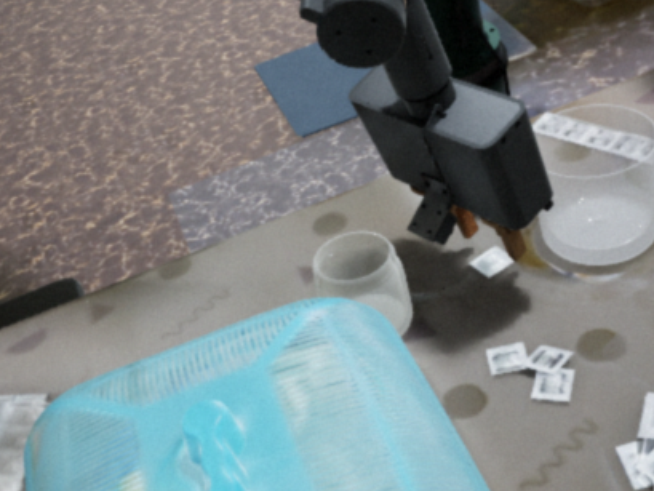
1. Could you estimate how far the clear cylindrical container seen at [594, 184] is from the camera? I need it in centimeters. Number only.
79.5
2. Distance, the clear cylindrical container seen at [594, 184] to the small white packet seen at [501, 258]? I need it in centimeters. Number only.
11.4
3. Out of pixel [478, 93] and the small white packet seen at [501, 258], which one is the farther away?
small white packet seen at [501, 258]
4. Pixel [414, 59] or pixel [349, 15], farther from camera?
pixel [414, 59]
5. Is the separation between pixel [480, 184] and the camera under 200 cm? Reply YES or NO.
YES
6. the camera and pixel [490, 120] more than 40 cm apart? Reply YES or NO.
YES
